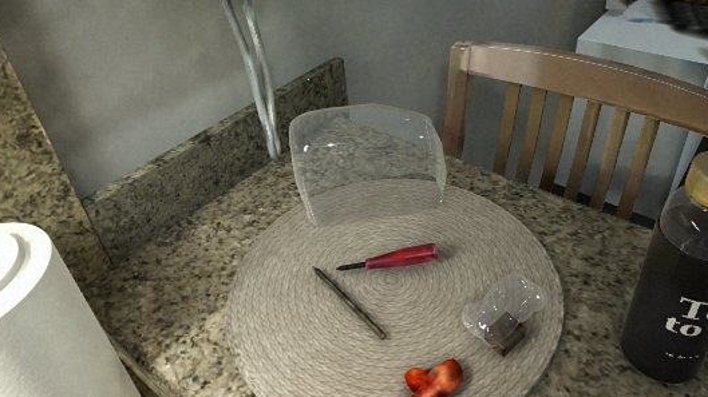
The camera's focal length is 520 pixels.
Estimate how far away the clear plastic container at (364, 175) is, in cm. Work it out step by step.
Real span ≈ 18.8 cm
Edge pixels: (294, 171), (442, 148)
Apparent span = √((442 − 294)² + (171 − 148)²) = 150 px
Distance = focal length × real span ÷ apparent span = 520 × 18.8 ÷ 150 = 65.2 cm
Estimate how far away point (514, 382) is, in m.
0.495
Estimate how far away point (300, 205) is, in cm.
73.2
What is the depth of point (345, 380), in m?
0.510
